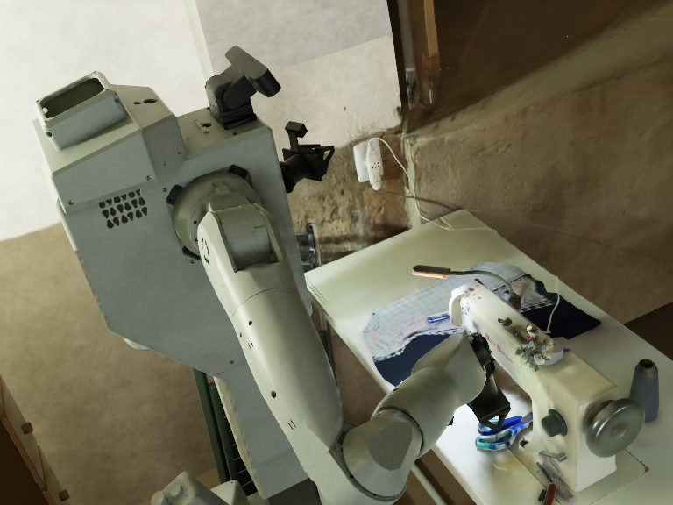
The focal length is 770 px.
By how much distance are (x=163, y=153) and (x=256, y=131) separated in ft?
0.57

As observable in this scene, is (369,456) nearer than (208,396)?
Yes

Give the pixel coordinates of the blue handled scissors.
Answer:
(490, 436)

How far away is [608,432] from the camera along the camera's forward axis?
130.8 centimetres

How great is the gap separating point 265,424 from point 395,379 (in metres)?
0.32

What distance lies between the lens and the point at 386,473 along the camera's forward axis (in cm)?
102.4

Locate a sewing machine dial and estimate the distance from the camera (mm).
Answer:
(551, 420), 1388 mm

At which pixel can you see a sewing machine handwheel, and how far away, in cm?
[610,426], 130.1 cm

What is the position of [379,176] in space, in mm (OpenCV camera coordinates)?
(123, -216, 2184)

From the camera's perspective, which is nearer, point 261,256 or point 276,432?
point 261,256

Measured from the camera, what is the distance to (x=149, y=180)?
1.24 m

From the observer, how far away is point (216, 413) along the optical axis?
2179 mm

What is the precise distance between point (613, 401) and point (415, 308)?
725mm

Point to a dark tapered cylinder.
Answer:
[648,377]

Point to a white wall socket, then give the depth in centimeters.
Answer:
[360, 147], 214.0 centimeters

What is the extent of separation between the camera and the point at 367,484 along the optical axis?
101.6cm

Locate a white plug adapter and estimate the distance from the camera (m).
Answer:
[371,166], 2.146 m

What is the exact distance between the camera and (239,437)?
1.71m

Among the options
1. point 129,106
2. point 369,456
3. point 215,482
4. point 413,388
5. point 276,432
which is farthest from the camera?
point 215,482

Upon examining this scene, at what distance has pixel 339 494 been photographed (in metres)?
1.03

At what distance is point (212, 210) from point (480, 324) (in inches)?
24.90

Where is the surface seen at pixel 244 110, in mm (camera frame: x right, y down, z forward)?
(-163, -252, 1365)

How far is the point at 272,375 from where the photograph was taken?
1088mm
